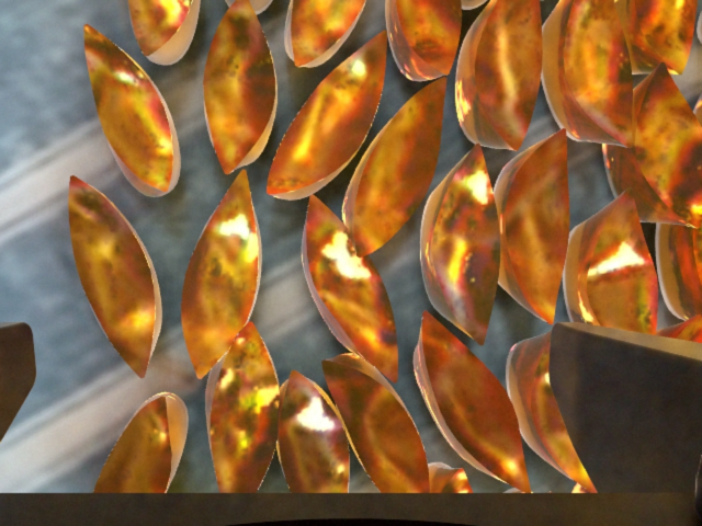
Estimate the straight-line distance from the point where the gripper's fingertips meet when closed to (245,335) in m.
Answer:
0.10

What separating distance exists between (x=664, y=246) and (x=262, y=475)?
159mm

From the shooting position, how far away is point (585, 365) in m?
0.10

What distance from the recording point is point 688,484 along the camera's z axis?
3.00 inches

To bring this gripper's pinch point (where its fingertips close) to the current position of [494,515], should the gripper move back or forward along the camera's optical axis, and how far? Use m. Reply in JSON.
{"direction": "back", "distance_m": 0.100}

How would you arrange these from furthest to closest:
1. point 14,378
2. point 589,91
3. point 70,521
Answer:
point 589,91 → point 14,378 → point 70,521

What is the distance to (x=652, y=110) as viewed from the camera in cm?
22.8

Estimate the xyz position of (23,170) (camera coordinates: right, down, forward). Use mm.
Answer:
(-110, -31, 232)

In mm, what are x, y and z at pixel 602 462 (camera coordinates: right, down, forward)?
(35, 27, 95)

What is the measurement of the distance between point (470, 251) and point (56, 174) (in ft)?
0.46

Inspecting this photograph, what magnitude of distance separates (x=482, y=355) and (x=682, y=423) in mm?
171

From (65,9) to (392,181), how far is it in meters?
0.13

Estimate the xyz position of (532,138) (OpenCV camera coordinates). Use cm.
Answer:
(6.5, -4.5, 25.0)

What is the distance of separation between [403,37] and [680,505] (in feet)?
0.74

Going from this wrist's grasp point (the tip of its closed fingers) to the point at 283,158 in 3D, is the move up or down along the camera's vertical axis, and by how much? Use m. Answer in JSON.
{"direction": "up", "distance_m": 0.049}

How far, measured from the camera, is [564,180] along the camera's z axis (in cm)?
22.6

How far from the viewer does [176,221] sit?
23.7 cm

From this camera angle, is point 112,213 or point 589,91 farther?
point 589,91

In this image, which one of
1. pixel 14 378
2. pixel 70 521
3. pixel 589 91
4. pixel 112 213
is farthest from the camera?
pixel 589 91

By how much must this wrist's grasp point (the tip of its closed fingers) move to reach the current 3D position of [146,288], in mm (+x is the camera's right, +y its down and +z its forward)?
(-53, -8, 95)

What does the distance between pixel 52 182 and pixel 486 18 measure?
6.04 inches

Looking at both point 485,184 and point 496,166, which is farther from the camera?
point 496,166

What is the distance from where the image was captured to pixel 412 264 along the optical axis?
245mm

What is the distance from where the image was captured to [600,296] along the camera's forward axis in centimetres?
22.9

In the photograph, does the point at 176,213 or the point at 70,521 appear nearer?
the point at 70,521

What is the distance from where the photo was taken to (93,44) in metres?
0.20

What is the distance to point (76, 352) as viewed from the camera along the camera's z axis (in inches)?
9.17
